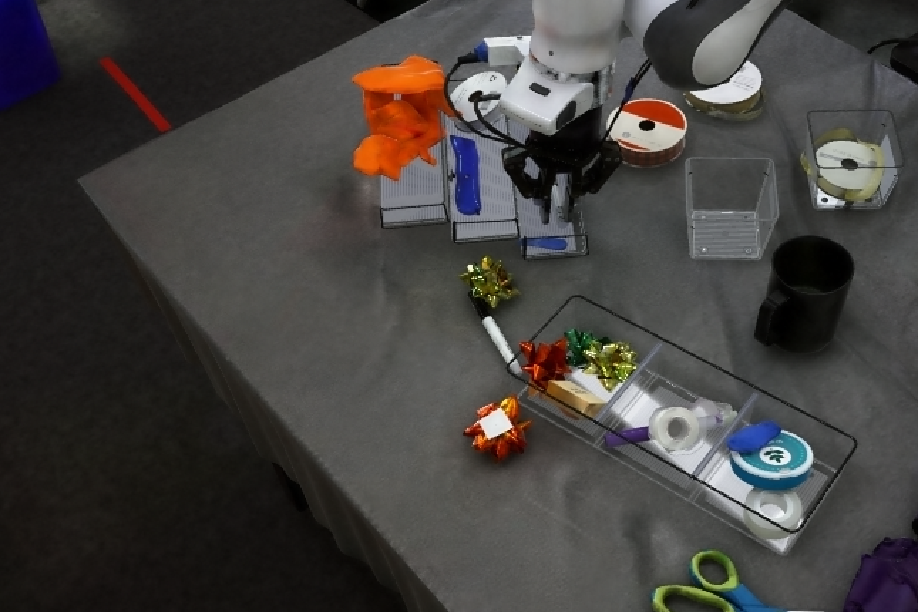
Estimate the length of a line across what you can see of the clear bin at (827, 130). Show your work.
True size: about 11.7 cm
Opposite edges: (855, 109), (855, 209)
Size in pixels = 209 - 109 = 100 px
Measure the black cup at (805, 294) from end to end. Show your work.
True size: about 12.4 cm
Opposite edges: (791, 352), (820, 236)
Size in pixels = sqrt((820 - 791)^2 + (352 - 236)^2) = 120 px
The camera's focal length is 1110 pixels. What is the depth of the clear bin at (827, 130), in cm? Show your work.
Distance = focal length * true size / size in pixels = 1110 * 11.7 / 100 = 129.9 cm
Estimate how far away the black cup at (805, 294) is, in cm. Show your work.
Distance = focal length * true size / size in pixels = 1110 * 12.4 / 120 = 114.7 cm
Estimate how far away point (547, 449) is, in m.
1.129
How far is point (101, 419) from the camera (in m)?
2.076
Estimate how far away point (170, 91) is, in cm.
264.1
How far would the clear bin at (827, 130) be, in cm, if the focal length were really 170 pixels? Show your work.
Distance = focal length * true size / size in pixels = 170 * 11.7 / 100 = 19.9 cm
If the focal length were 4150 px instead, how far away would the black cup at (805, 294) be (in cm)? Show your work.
Distance = focal length * true size / size in pixels = 4150 * 12.4 / 120 = 428.8 cm
